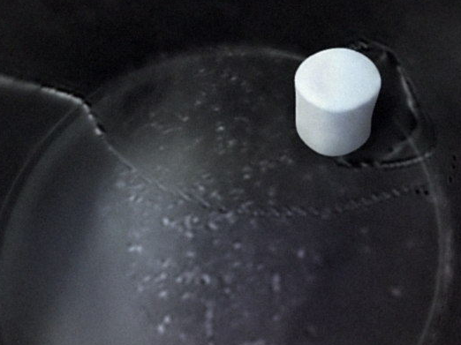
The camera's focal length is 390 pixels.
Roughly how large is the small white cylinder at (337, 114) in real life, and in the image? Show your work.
Physical size ≈ 3.7 cm
Edge pixels: (337, 48), (337, 155)
Apparent size = 155 - 48 = 107 px
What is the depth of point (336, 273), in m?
0.118
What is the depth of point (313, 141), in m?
0.137
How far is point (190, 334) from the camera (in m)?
0.113
